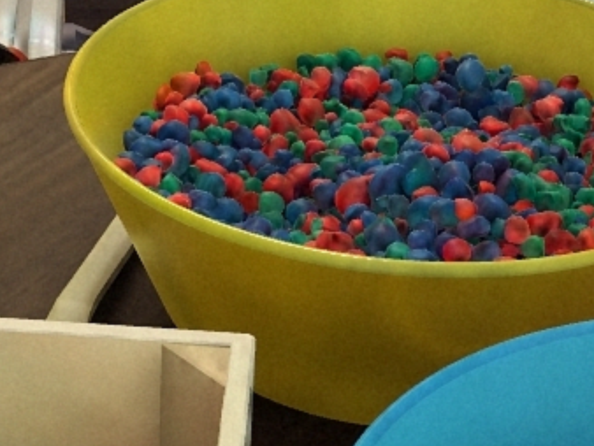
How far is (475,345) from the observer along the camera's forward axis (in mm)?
454

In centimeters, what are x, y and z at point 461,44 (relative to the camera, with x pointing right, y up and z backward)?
(4.8, 5.2, -57.8)

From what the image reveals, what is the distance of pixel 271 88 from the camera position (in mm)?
566

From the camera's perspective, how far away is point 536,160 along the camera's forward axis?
52.6 cm

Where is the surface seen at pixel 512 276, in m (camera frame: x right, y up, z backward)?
(0.047, -0.012, -0.434)

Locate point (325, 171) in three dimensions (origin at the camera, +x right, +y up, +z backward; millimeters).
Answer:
(8, 14, -526)

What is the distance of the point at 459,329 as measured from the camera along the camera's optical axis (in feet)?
1.469

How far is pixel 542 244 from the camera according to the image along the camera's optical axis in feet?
1.594

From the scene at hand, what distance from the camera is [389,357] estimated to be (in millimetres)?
457

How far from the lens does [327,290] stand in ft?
1.443

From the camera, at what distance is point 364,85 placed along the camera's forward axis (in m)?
0.567

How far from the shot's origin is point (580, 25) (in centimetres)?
56.3
